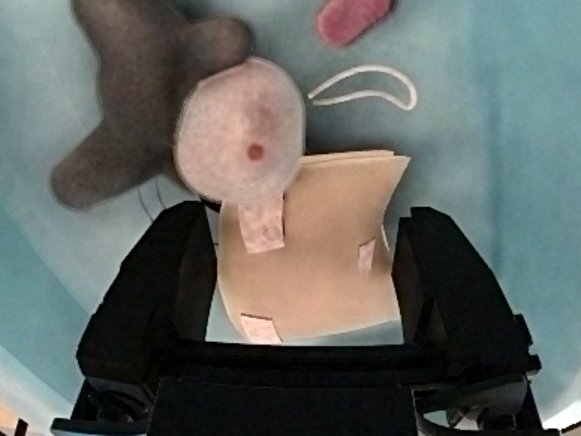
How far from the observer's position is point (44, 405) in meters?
0.114

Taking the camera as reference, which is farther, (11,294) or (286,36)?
(11,294)

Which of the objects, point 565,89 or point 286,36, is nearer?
point 565,89

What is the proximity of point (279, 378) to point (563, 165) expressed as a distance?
7.8 cm

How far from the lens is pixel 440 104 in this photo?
10.2cm

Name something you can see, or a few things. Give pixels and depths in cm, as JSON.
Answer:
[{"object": "gray plush mouse", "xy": [177, 69], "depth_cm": 7.5}]

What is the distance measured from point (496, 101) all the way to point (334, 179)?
48mm

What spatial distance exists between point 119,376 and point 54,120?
0.079 meters

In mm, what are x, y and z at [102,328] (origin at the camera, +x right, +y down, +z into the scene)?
(-38, 23, 75)

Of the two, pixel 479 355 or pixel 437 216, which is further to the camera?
pixel 437 216

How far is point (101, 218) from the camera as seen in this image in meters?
0.129

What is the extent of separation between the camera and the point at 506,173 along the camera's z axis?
0.107 m

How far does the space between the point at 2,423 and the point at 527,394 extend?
0.729 metres

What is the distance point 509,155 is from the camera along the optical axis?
0.335ft

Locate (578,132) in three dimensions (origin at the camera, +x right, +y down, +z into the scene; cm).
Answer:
(6.0, -1.7, 6.9)

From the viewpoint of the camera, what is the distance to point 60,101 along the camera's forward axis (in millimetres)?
102

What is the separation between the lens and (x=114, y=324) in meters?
0.076

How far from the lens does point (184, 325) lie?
0.088 metres
